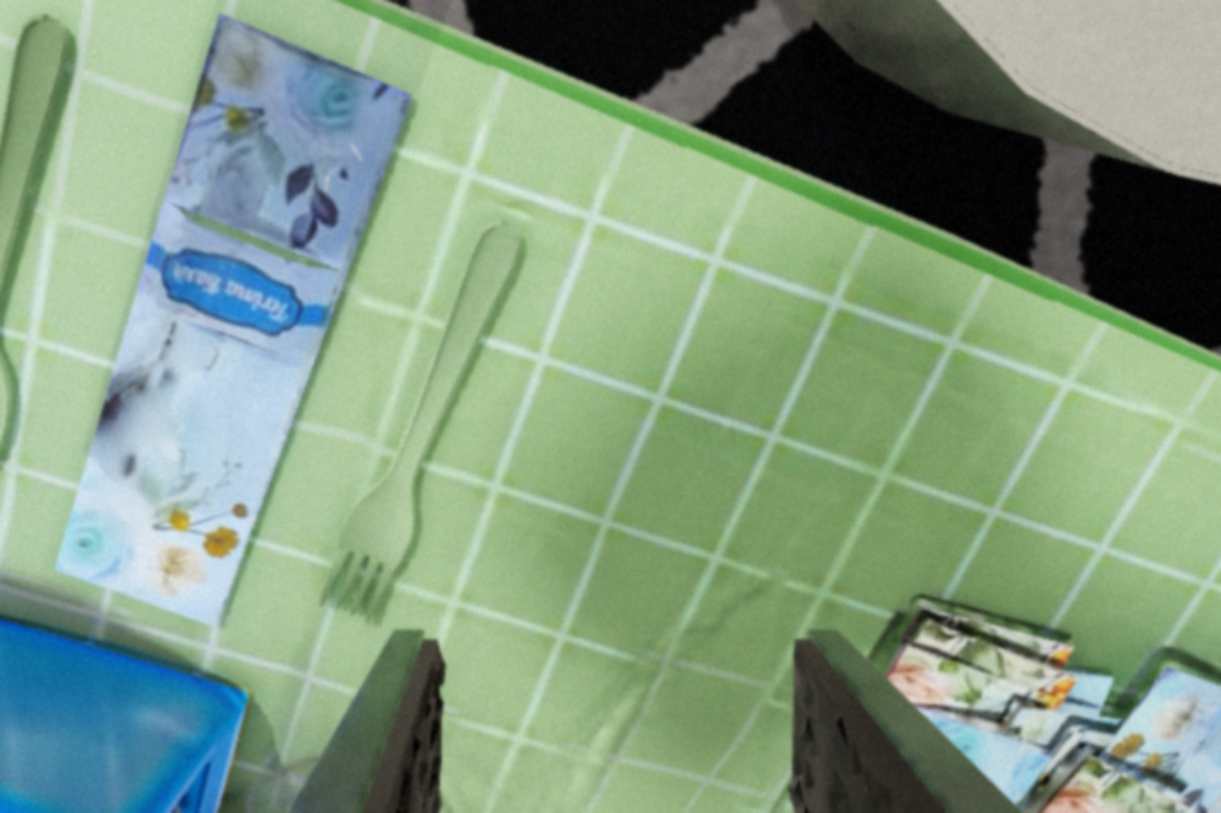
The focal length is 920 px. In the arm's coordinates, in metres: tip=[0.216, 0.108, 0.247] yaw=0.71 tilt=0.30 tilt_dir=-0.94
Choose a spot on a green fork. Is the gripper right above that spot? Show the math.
Green fork: at (468, 317)
Going straight down, the gripper lands at: (585, 294)
Offset right in the picture ≈ -0.037 m
Offset up in the picture ≈ -0.008 m
Picture right, in the arm's axes = (cos(yaw), sin(yaw)) = (cos(0.71), sin(0.71)) = (0.758, 0.652)
Picture up, in the arm's axes = (-sin(yaw), cos(yaw)) = (-0.652, 0.758)
Move = offset right × picture right + offset up × picture up = -0.037 × (0.758, 0.652) + (-0.008) × (-0.652, 0.758) = (-0.023, -0.030) m
New position = tip + move = (0.216, 0.108) + (-0.023, -0.030) = (0.193, 0.078) m
Distance to move = √((-0.023)² + (-0.030)²) = 0.038 m
Lined up (within 0.02 m)? 0.038 ≥ 0.02, so no
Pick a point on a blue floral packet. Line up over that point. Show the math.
Blue floral packet: at (317, 116)
Going straight down, the gripper lands at: (585, 294)
Offset right in the picture ≈ -0.079 m
Offset up in the picture ≈ 0.056 m
Picture right, in the arm's axes = (cos(yaw), sin(yaw)) = (cos(0.71), sin(0.71)) = (0.758, 0.652)
Picture up, in the arm's axes = (-sin(yaw), cos(yaw)) = (-0.652, 0.758)
Move = offset right × picture right + offset up × picture up = -0.079 × (0.758, 0.652) + 0.056 × (-0.652, 0.758) = (-0.096, -0.009) m
New position = tip + move = (0.216, 0.108) + (-0.096, -0.009) = (0.120, 0.099) m
Distance to move = √((-0.096)² + (-0.009)²) = 0.096 m
Lined up before the move (within 0.02 m)? 0.096 ≥ 0.02, so no
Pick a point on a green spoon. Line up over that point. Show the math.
Green spoon: at (45, 32)
Going straight down, the gripper lands at: (585, 294)
Offset right in the picture ≈ -0.160 m
Offset up in the picture ≈ 0.079 m
Picture right, in the arm's axes = (cos(yaw), sin(yaw)) = (cos(0.71), sin(0.71)) = (0.758, 0.652)
Picture up, in the arm's axes = (-sin(yaw), cos(yaw)) = (-0.652, 0.758)
Move = offset right × picture right + offset up × picture up = -0.160 × (0.758, 0.652) + 0.079 × (-0.652, 0.758) = (-0.173, -0.044) m
New position = tip + move = (0.216, 0.108) + (-0.173, -0.044) = (0.043, 0.064) m
Distance to move = √((-0.173)² + (-0.044)²) = 0.179 m
Lined up before the move (within 0.02 m)? 0.179 ≥ 0.02, so no
